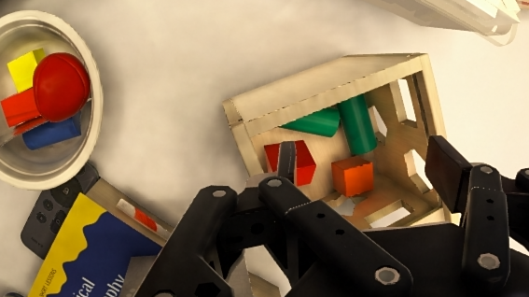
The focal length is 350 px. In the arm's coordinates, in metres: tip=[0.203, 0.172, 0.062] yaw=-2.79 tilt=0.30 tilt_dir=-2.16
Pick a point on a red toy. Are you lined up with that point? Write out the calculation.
Red toy: at (61, 87)
Where the gripper would land: (291, 111)
Error right in the picture: about -0.189 m
Error up in the picture: about 0.039 m
Picture right, in the arm's axes = (cos(yaw), sin(yaw)) = (cos(-2.79), sin(-2.79)) = (-0.939, -0.344)
Picture up, in the arm's axes = (-sin(yaw), cos(yaw)) = (0.344, -0.939)
Move = error right * picture right + error up * picture up = -0.189 * (-0.939, -0.344) + 0.039 * (0.344, -0.939) = (0.191, 0.028) m
Target = tip + move = (0.203, 0.172) + (0.191, 0.028) = (0.394, 0.200) m
Length of the move = sqrt(0.191^2 + 0.028^2) = 0.193 m
Lined up (within 0.02 m)? 0.193 >= 0.02, so no
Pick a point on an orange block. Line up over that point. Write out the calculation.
Orange block: at (353, 172)
Where the gripper would land: (291, 111)
Error right in the picture: about 0.057 m
Error up in the picture: about -0.062 m
Picture right, in the arm's axes = (cos(yaw), sin(yaw)) = (cos(-2.79), sin(-2.79)) = (-0.939, -0.344)
Picture up, in the arm's axes = (-sin(yaw), cos(yaw)) = (0.344, -0.939)
Move = error right * picture right + error up * picture up = 0.057 * (-0.939, -0.344) + (-0.062) * (0.344, -0.939) = (-0.075, 0.039) m
Target = tip + move = (0.203, 0.172) + (-0.075, 0.039) = (0.128, 0.211) m
Length of the move = sqrt((-0.075)^2 + 0.039^2) = 0.085 m
Lined up already (within 0.02 m)? 0.085 >= 0.02, so no
